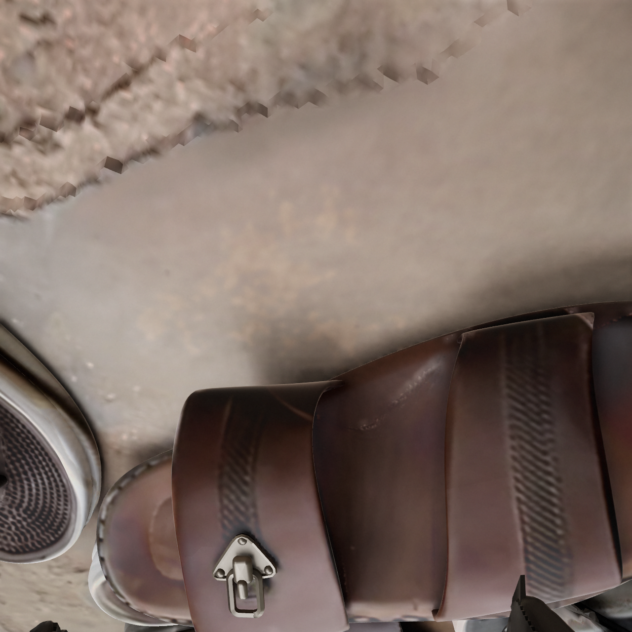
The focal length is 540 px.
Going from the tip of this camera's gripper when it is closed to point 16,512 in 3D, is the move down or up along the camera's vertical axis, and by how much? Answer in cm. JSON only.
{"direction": "down", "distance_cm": 5.9}

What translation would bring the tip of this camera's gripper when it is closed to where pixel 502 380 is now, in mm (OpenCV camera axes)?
(74, -30, 110)

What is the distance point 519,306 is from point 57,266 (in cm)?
20.5

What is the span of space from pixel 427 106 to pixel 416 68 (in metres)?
0.013

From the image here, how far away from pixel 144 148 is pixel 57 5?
0.056m

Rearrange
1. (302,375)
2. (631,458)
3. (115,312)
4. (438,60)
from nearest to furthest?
(438,60) < (631,458) < (115,312) < (302,375)

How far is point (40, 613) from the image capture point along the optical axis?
420mm

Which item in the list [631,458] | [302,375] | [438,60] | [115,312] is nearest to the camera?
[438,60]

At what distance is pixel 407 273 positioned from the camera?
0.232m

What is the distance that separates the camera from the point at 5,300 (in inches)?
9.51

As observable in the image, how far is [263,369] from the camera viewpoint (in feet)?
0.872

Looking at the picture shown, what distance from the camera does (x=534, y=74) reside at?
184 mm

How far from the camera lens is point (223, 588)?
19.3 cm

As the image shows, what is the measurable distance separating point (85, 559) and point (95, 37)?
33.3cm

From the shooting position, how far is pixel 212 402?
0.697 ft

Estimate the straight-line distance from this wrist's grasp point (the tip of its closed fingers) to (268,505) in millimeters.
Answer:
97

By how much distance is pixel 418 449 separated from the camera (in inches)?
9.24

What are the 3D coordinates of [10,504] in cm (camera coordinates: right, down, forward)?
(-17.3, 10.7, 30.3)

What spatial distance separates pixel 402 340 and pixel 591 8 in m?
0.146

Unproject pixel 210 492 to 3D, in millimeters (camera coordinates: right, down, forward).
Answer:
(-38, 64, 194)

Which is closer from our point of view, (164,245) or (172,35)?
(172,35)

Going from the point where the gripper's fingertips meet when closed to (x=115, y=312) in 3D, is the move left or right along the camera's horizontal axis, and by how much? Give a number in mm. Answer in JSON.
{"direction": "left", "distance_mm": 88}

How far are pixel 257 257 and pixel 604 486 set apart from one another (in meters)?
0.156

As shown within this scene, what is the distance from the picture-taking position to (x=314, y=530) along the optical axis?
183 mm

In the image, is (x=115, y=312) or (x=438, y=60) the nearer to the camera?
(x=438, y=60)

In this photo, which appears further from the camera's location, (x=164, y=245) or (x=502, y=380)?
(x=164, y=245)

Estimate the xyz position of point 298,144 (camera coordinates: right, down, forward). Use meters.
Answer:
(-0.007, -0.064, 0.199)
